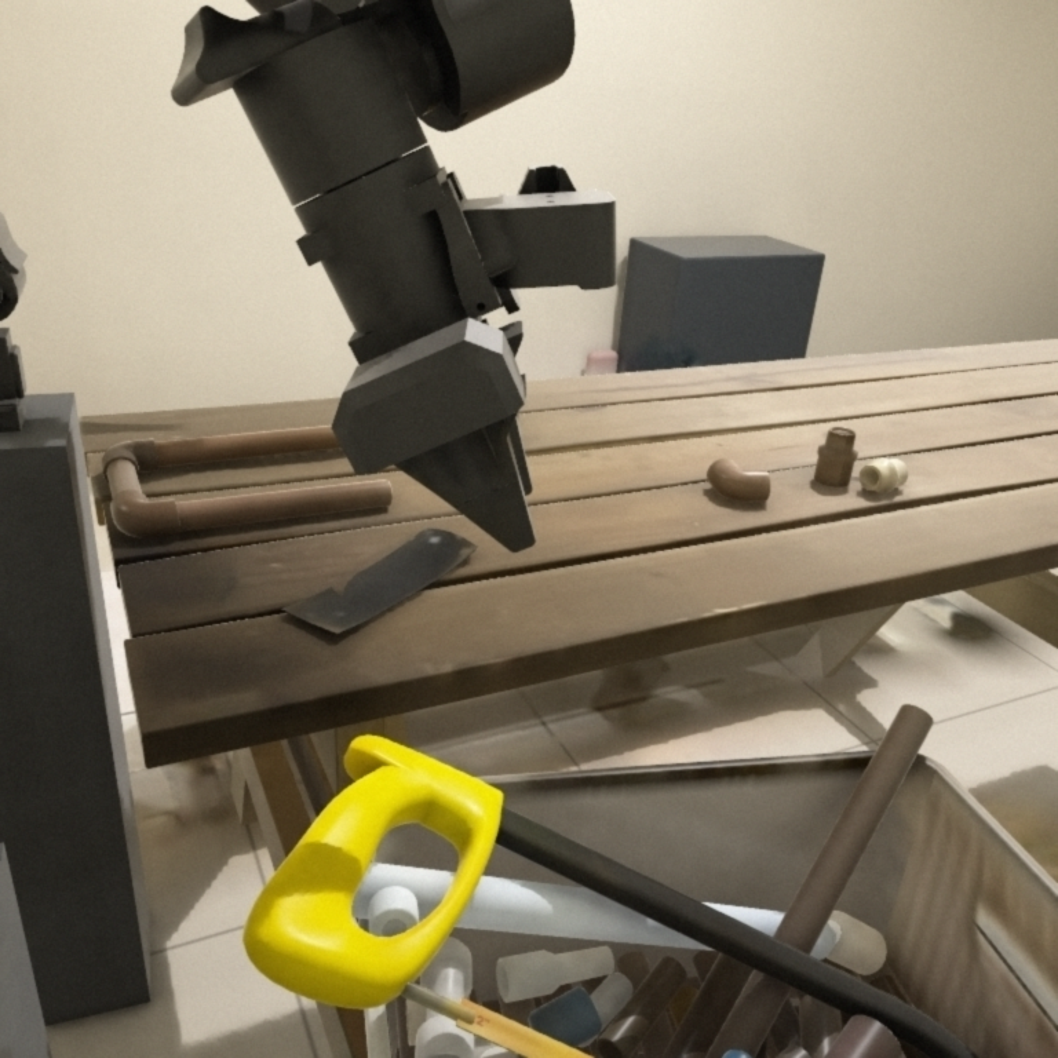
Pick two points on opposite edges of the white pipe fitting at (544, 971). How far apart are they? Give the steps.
Physical span ≈ 7.1 cm
Endpoints: (497, 981), (612, 958)
Span in pixels = sqrt((612 - 497)^2 + (981 - 958)^2) = 117 px
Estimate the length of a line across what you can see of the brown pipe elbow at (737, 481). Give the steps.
Physical span ≈ 5.6 cm
Endpoints: (706, 472), (769, 490)
Span in pixels = sqrt((769 - 706)^2 + (490 - 472)^2) = 66 px
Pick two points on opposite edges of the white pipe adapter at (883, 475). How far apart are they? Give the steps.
Physical span ≈ 4.3 cm
Endpoints: (859, 475), (907, 475)
Span in pixels = 907 - 859 = 48 px
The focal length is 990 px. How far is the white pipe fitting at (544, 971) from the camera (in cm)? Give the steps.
Distance from the camera = focal length * physical span / span in pixels = 990 * 7.1 / 117 = 60.1 cm
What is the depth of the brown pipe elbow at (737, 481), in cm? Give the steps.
Distance from the camera = focal length * physical span / span in pixels = 990 * 5.6 / 66 = 84.0 cm
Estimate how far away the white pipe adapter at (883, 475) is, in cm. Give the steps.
Distance from the camera = focal length * physical span / span in pixels = 990 * 4.3 / 48 = 88.7 cm
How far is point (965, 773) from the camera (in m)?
1.617
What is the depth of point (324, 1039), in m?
1.118
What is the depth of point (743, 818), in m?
0.606
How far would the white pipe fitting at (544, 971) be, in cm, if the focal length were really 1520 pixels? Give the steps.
Distance from the camera = focal length * physical span / span in pixels = 1520 * 7.1 / 117 = 92.2 cm
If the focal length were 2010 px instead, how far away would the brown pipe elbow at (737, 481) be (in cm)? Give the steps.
Distance from the camera = focal length * physical span / span in pixels = 2010 * 5.6 / 66 = 170.5 cm
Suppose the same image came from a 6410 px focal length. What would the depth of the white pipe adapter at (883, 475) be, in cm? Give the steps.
Distance from the camera = focal length * physical span / span in pixels = 6410 * 4.3 / 48 = 574.2 cm
